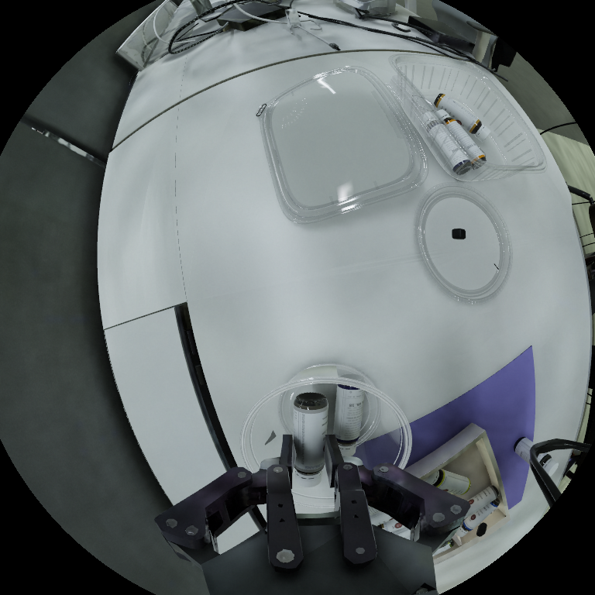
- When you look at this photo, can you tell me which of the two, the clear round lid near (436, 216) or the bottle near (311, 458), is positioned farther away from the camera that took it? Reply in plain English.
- The clear round lid lies farther out.
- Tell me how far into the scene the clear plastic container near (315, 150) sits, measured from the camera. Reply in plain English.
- Maybe 185 millimeters.
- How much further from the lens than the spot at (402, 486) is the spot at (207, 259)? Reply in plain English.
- Close to 143 millimeters.
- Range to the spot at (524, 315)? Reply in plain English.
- The spot at (524, 315) sits about 163 millimeters away.
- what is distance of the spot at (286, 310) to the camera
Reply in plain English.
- Depth: 203 millimeters.
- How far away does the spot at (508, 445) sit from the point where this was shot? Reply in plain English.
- 154 millimeters.
